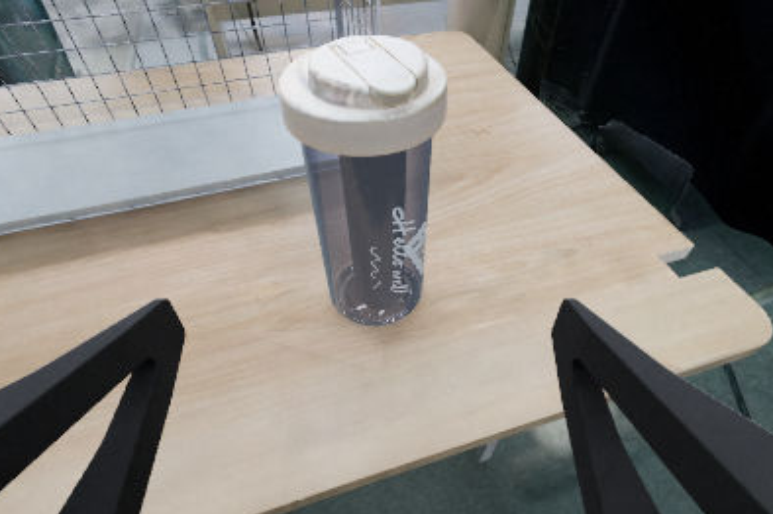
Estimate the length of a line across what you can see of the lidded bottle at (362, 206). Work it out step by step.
Real span ≈ 17.8 cm
Edges: (362, 35), (362, 325)
Span in the image = 325 - 35 = 290 px
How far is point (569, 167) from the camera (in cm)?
44.8
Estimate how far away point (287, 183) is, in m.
0.43
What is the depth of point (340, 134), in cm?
18.9
